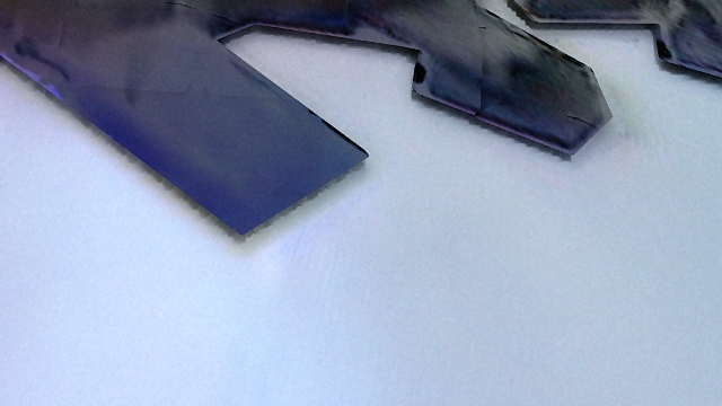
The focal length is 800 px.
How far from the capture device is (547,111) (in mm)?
285

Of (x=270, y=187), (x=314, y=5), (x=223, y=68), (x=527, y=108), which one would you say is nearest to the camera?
(x=270, y=187)

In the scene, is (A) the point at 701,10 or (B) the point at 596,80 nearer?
(B) the point at 596,80

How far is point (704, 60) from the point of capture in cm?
31.4

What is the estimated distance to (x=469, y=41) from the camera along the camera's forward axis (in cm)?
30.0

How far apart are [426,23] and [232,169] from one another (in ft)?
0.358

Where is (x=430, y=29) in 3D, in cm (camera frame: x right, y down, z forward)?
(2.7, -6.8, 31.5)

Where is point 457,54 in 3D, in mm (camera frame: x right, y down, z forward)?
(36, -56, 299)

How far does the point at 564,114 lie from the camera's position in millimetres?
286

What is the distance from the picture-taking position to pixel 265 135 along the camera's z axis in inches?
10.81

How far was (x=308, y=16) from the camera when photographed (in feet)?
1.078

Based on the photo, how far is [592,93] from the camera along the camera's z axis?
0.299 meters

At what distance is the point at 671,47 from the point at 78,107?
0.230 m

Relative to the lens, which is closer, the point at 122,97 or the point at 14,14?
the point at 122,97

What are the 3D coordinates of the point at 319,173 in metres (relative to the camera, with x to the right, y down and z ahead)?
(-0.013, -0.010, 0.261)

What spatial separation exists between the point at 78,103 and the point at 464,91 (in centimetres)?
14.0

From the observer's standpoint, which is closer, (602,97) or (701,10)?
(602,97)

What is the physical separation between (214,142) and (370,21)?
0.318 feet

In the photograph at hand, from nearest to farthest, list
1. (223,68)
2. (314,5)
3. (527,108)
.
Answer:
(527,108), (223,68), (314,5)

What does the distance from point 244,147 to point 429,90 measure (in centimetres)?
7.3

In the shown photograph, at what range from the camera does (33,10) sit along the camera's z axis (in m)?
0.319

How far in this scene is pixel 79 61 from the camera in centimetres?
30.1

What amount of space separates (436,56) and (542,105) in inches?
1.84
